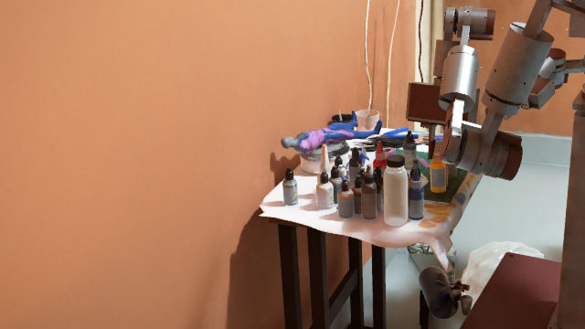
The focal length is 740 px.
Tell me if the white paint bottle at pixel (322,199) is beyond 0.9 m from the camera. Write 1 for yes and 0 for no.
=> 1
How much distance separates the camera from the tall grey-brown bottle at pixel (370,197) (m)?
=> 1.61 m.
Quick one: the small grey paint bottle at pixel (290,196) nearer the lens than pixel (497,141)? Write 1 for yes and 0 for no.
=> 0
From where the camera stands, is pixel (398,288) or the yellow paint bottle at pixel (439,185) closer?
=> The yellow paint bottle at pixel (439,185).
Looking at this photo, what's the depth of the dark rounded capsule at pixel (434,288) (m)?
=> 2.31 m.
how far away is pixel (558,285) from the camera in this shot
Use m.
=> 2.07 m.
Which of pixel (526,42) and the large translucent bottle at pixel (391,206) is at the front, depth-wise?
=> Pixel (526,42).
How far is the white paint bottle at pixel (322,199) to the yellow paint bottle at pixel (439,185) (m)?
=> 0.27 m.
